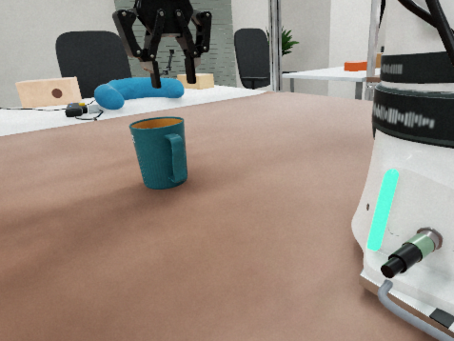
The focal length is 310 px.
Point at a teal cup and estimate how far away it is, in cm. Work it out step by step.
Pixel: (165, 133)
Opposite edges: (137, 155), (186, 150)
Size in the image = √((186 − 137)² + (155 − 150)²) = 49 px
True size ≈ 7.2 cm
Depth = focal length × true size ÷ size in the image = 310 × 7.2 ÷ 49 = 45.6 cm
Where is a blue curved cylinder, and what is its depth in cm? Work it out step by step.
Pixel: (125, 89)
Opposite edges: (94, 98), (180, 82)
Size in the image = √((180 − 94)² + (98 − 82)²) = 87 px
True size ≈ 35.9 cm
Depth = focal length × true size ÷ size in the image = 310 × 35.9 ÷ 87 = 127.9 cm
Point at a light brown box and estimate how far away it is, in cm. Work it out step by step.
Pixel: (43, 89)
Opposite edges: (47, 79), (49, 106)
Size in the image = √((49 − 47)² + (106 − 79)²) = 27 px
True size ≈ 12.3 cm
Depth = focal length × true size ÷ size in the image = 310 × 12.3 ÷ 27 = 141.2 cm
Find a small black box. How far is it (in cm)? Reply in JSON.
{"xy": [71, 110], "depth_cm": 111.8}
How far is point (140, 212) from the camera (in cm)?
40.7
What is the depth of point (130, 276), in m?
0.291
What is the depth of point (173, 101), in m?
1.356
